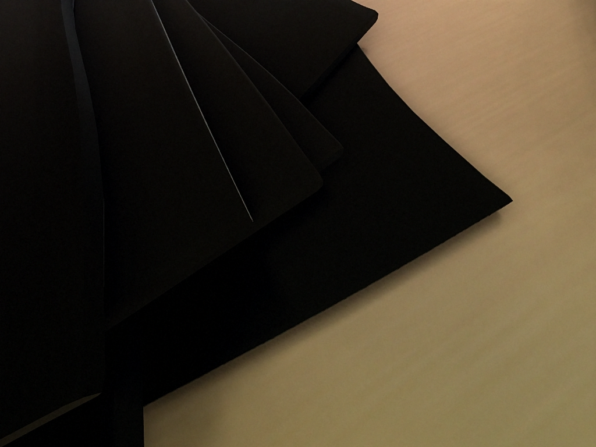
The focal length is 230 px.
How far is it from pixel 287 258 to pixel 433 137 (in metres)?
0.072

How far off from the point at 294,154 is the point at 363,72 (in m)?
0.084

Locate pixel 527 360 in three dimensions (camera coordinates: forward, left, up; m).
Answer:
(0.061, -0.062, -0.037)

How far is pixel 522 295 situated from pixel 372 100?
8.9 centimetres

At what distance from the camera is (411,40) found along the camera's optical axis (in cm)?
12.8

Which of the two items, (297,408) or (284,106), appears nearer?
(297,408)

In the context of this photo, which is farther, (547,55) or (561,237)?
(547,55)

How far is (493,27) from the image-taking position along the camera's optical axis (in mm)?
127

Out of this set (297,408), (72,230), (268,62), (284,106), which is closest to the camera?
(72,230)

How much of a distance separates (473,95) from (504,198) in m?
0.061

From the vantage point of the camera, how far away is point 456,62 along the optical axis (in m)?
0.117

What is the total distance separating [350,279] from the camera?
0.068m

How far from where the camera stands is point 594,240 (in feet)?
0.240

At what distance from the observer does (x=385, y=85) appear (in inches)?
4.04

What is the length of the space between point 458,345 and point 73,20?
0.152m

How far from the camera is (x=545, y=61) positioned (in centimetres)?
11.1

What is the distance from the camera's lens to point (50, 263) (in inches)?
1.18

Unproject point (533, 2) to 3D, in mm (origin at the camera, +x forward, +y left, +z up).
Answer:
(133, -138, 129)

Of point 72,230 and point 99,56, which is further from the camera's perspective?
point 99,56

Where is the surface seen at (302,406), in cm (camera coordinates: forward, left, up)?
(6.2, -0.1, -5.0)

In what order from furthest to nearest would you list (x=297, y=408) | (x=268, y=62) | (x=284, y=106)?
1. (x=268, y=62)
2. (x=284, y=106)
3. (x=297, y=408)

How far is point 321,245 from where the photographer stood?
0.074 metres

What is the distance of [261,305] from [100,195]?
1.84 inches
